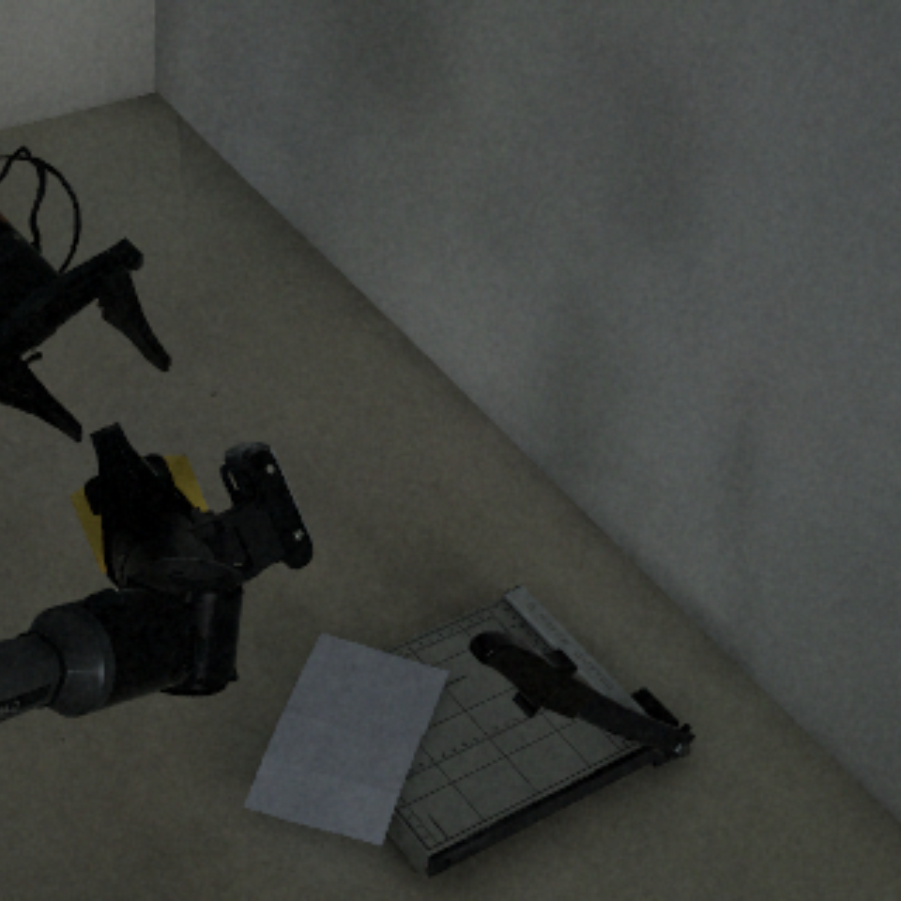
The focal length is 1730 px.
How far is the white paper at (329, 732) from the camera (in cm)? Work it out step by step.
Real size: about 10.5 cm
Endpoints: (281, 714), (410, 764)
Size in pixels = sqrt((410 - 281)^2 + (764 - 714)^2) = 138 px
Depth = focal length * real size / size in pixels = 1730 * 10.5 / 138 = 131.6 cm
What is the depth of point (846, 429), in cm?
127.6
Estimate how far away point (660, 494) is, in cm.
145.9
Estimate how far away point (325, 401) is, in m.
1.65
